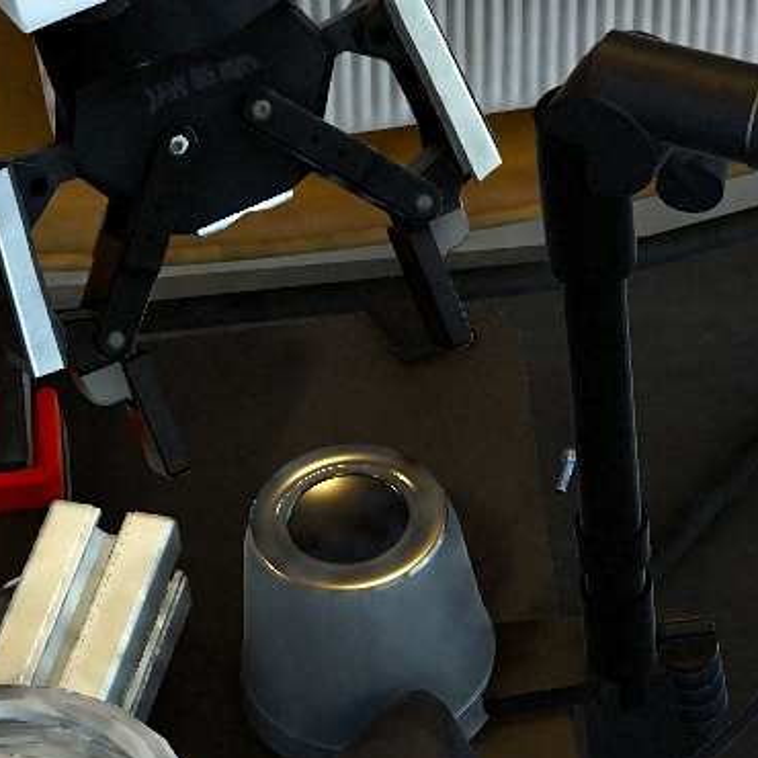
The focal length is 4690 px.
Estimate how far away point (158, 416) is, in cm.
132.4
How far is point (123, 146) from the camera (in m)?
1.310
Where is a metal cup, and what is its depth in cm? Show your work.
Location: (380, 584)
Opposite edges: (244, 629), (472, 575)
Size in the image = √((472 - 244)² + (629 - 575)²) = 234 px
True size ≈ 6.8 cm
Distance from the camera = focal length × true size / size in the image = 4690 × 6.8 / 234 = 136.3 cm
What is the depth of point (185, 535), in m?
1.433
